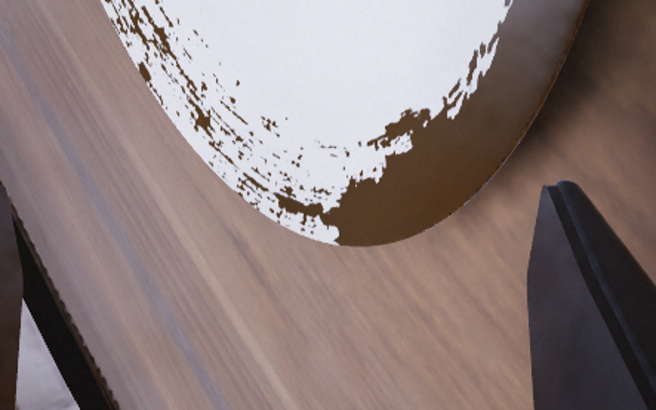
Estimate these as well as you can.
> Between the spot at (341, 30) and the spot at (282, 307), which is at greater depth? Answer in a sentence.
Of the spot at (341, 30) and the spot at (282, 307), the camera is farther from the spot at (282, 307).
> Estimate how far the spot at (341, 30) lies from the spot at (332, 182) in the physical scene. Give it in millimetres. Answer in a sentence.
The distance of the spot at (332, 182) from the spot at (341, 30) is about 35 millimeters.
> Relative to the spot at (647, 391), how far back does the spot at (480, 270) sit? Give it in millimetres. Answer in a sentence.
With the spot at (647, 391) set to zero depth, the spot at (480, 270) sits at 140 millimeters.
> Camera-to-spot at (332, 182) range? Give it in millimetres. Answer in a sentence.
From where the picture was taken, the spot at (332, 182) is about 226 millimeters away.
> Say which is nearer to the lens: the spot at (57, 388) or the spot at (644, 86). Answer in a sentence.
Measured from the camera, the closer of the spot at (57, 388) and the spot at (644, 86) is the spot at (644, 86).
